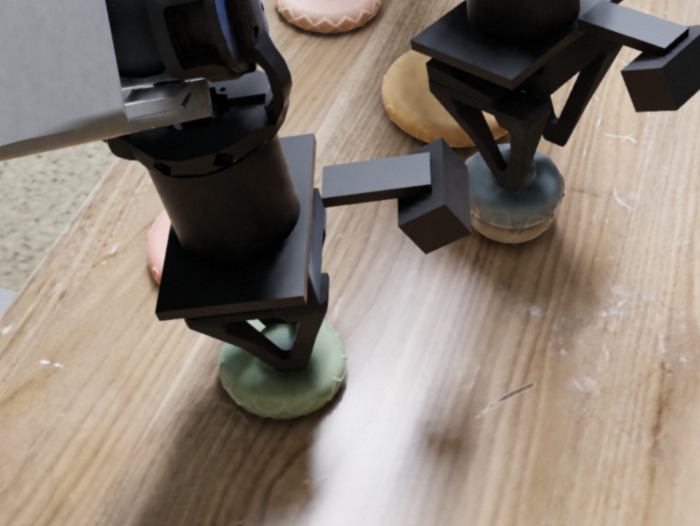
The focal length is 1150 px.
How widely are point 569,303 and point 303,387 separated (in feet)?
0.539

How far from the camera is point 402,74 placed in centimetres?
74.5

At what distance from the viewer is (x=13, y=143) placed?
35.1cm

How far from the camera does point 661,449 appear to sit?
577 mm

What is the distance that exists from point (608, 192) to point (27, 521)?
384 millimetres

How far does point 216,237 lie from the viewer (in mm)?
489

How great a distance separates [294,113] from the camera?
0.745m

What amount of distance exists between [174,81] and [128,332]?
0.223m

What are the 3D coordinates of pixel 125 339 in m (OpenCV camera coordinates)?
(-0.121, 0.041, 0.620)

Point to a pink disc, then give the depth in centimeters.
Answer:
(330, 6), 79.4 centimeters

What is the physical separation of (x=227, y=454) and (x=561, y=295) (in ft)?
0.685

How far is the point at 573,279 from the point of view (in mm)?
652

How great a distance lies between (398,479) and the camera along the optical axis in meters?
0.564

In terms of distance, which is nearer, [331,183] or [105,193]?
[331,183]

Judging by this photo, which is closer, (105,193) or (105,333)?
(105,333)

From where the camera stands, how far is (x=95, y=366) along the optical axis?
60.8 cm

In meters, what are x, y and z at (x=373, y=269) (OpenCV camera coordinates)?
(0.013, 0.003, 0.656)

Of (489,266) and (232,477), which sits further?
(489,266)
